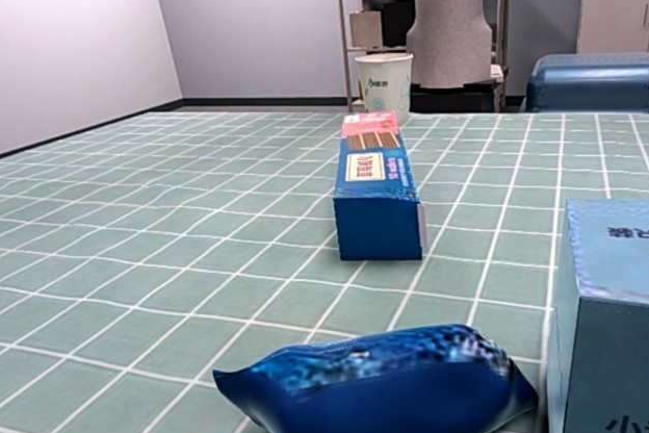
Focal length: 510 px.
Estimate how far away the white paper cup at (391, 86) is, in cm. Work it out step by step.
Physical span ≈ 6.1 cm
Endpoints: (361, 85), (409, 88)
Apparent span = √((409 - 361)² + (88 - 85)²) = 48 px
Depth = focal length · physical span / apparent span = 510 · 6.1 / 48 = 64.8 cm
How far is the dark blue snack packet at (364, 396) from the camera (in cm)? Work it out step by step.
Physical span ≈ 10.4 cm
Endpoints: (245, 413), (523, 374)
Apparent span = √((523 - 245)² + (413 - 374)²) = 281 px
Depth = focal length · physical span / apparent span = 510 · 10.4 / 281 = 18.9 cm
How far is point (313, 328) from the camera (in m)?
0.27
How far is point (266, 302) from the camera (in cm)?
29.4
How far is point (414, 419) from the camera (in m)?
0.18
